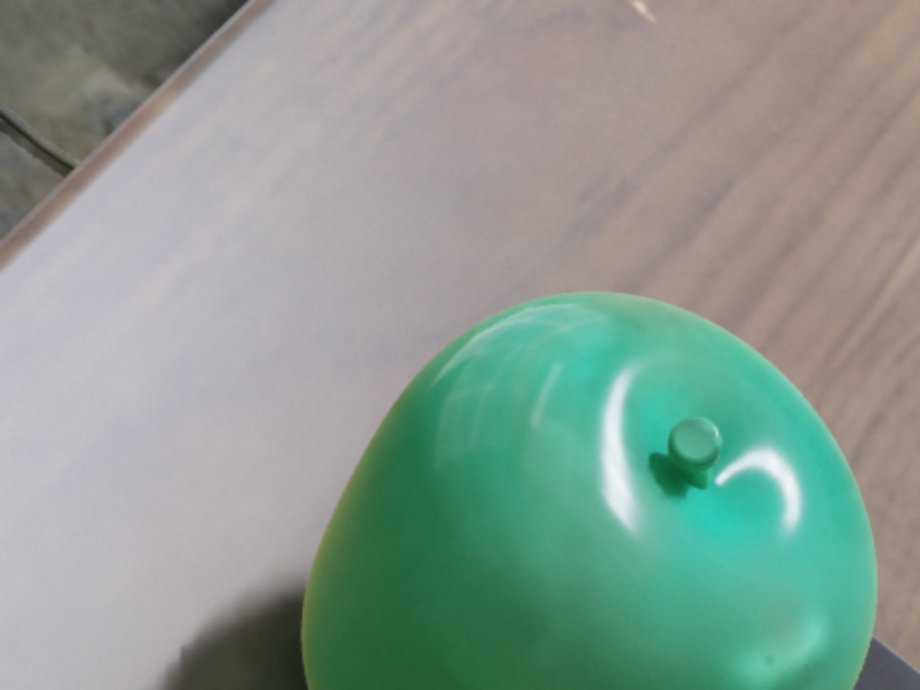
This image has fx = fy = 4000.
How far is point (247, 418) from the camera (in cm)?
56.8
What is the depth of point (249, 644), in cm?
54.5
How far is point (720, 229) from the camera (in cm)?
65.5
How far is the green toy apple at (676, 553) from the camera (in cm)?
52.1
